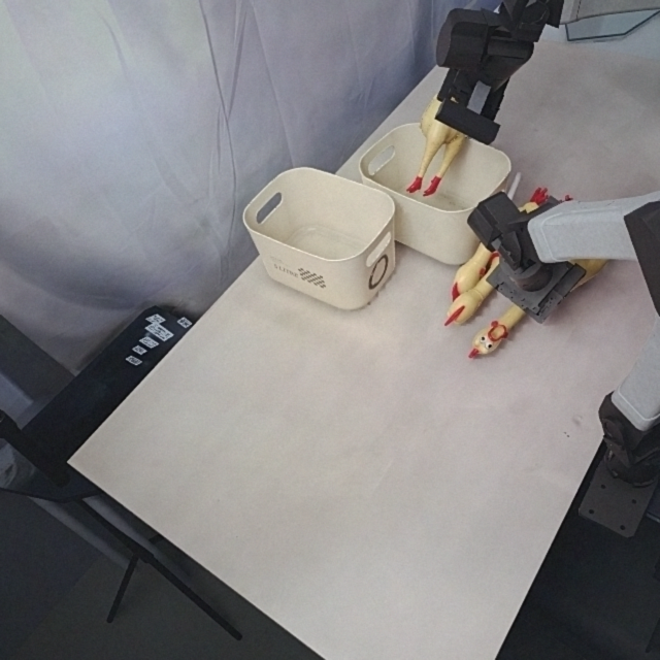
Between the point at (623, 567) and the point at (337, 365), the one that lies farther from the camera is the point at (623, 567).
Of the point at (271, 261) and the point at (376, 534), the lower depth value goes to the point at (376, 534).
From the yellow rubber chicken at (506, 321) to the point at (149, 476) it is 61 cm.
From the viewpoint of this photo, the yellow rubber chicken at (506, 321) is 102 cm away.
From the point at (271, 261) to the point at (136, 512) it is 47 cm.
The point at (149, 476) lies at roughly 100 cm from the camera.
